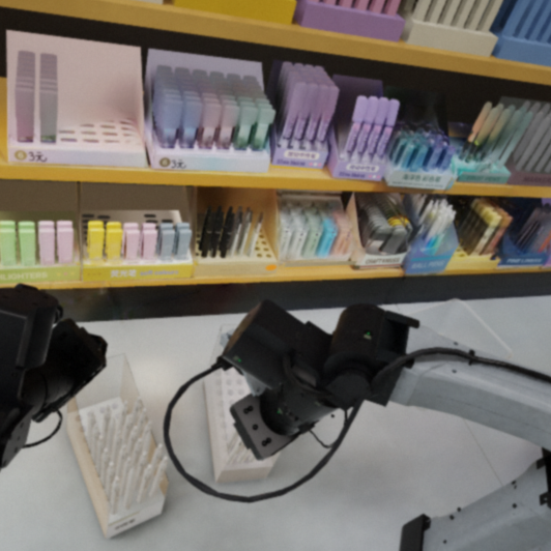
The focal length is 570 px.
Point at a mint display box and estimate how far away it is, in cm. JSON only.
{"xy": [473, 167], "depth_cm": 104.6}
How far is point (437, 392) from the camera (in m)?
0.492
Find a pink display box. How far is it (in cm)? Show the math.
Position in the image: (74, 110)
Edges: (7, 95), (142, 101)
Span in the image = √((142 − 7)² + (101 − 95)²) = 135 px
Real span ≈ 19.3 cm
Distance from the camera = focal length × real span ÷ span in the image = 570 × 19.3 ÷ 135 = 81.5 cm
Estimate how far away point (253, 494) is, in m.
0.823
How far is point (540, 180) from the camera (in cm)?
110.5
